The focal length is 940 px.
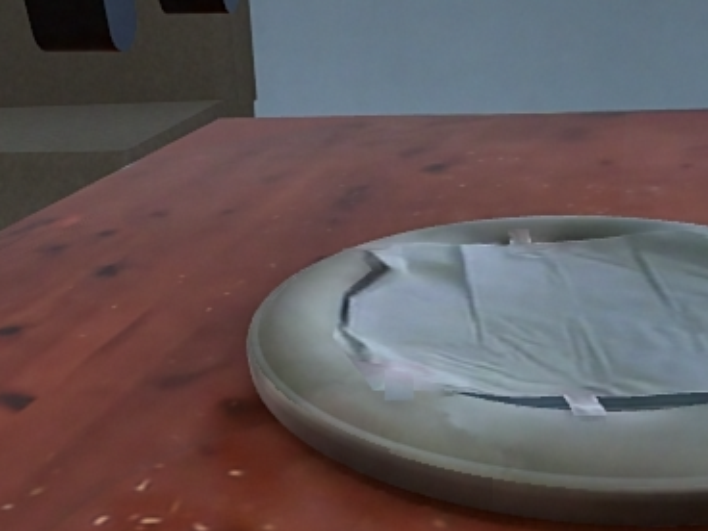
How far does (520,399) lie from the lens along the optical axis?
311 mm

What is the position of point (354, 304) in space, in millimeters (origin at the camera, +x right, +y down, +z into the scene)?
(0, 16, 379)

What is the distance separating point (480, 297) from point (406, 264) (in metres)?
0.046

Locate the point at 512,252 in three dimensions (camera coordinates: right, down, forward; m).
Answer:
(0.069, -0.005, 0.433)

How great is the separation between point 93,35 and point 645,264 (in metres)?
0.247

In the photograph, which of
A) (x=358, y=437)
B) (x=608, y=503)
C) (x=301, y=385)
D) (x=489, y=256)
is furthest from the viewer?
(x=489, y=256)

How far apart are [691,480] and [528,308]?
12.1cm

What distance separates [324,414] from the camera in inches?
11.79

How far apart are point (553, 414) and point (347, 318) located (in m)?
0.101

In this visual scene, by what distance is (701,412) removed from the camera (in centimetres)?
28.6

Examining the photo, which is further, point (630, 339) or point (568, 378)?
point (630, 339)

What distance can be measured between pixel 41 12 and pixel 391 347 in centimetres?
20.4

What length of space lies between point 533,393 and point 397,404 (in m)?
0.044

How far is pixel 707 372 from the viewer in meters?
0.316

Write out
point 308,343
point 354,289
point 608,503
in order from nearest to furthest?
point 608,503 → point 308,343 → point 354,289

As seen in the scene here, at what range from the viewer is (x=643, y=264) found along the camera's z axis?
0.410 m

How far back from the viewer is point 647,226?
1.462 feet

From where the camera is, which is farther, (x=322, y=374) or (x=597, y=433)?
(x=322, y=374)

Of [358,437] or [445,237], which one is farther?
[445,237]

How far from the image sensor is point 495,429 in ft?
0.913

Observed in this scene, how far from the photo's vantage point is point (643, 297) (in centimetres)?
37.6

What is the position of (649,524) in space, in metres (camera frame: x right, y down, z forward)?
(0.078, 0.069, 0.261)

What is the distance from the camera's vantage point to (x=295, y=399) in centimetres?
31.0
